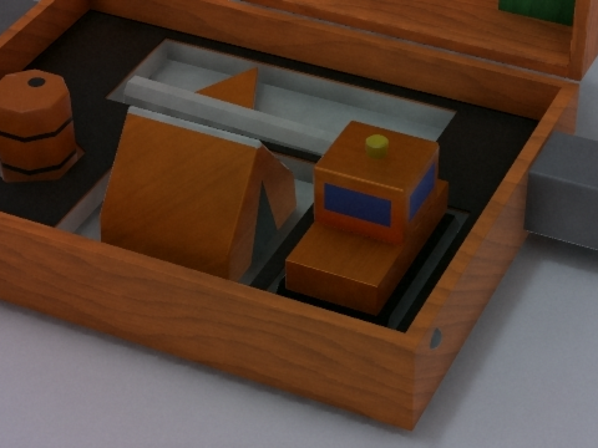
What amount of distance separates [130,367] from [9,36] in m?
0.089

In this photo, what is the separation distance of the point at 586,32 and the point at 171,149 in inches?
3.42

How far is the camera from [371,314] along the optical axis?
296 mm

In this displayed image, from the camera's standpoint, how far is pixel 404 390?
0.284m

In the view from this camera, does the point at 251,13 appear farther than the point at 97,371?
Yes

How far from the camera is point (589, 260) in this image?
32.7cm

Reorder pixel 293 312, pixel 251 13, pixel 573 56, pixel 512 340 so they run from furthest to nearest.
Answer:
pixel 251 13, pixel 573 56, pixel 512 340, pixel 293 312

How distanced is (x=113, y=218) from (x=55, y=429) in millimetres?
45

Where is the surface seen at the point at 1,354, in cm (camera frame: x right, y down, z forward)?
(-5.4, 2.4, 30.8)

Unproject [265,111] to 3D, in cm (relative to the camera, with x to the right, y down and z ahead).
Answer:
(-0.7, -2.4, 36.1)

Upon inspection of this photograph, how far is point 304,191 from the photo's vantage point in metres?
0.338

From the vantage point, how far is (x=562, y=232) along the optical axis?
32.2 centimetres

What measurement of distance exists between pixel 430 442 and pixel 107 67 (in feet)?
0.401

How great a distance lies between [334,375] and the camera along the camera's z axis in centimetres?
28.9

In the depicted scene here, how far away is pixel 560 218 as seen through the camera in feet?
1.051

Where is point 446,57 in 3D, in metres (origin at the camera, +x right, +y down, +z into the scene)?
(0.031, -0.035, 0.347)

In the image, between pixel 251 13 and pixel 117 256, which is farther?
pixel 251 13

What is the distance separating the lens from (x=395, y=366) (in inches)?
11.08

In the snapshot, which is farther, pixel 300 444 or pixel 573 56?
pixel 573 56

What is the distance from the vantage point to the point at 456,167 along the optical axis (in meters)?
0.334

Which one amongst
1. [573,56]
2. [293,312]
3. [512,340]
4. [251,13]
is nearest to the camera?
[293,312]

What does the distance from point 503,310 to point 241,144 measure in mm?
59

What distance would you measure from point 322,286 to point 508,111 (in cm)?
7.3
